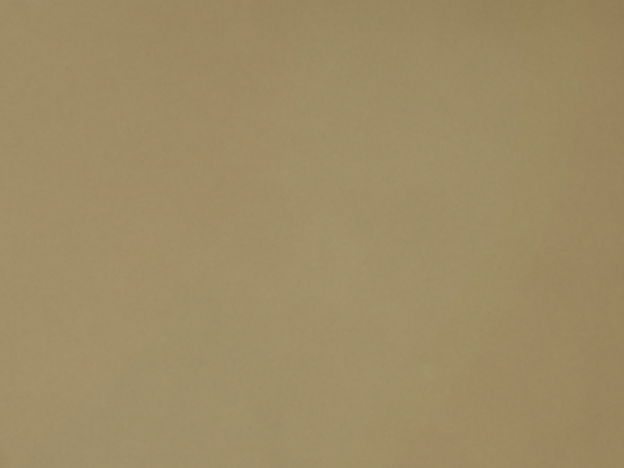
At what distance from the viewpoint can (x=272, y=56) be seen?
67.9cm

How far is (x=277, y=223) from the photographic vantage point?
2.076ft

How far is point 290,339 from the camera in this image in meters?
0.605

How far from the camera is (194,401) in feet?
1.929

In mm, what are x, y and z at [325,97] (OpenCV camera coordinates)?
(7, -74, 669)

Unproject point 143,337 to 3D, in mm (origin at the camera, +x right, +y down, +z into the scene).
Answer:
(-82, 50, 601)

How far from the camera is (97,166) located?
0.642 meters

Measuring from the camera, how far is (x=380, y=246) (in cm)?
63.0

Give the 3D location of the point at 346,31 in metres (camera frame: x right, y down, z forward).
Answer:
(0.019, -0.114, 0.690)

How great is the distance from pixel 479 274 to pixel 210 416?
0.153 meters

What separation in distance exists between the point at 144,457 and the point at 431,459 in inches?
5.21

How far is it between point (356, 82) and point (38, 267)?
0.654 feet

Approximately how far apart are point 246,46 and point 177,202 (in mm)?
105

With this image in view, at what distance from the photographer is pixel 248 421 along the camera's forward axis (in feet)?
1.920

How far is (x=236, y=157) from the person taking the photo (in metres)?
0.649

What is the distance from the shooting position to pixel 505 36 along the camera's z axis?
0.694 metres

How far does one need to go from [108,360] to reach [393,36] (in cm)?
24.4

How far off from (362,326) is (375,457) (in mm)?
65
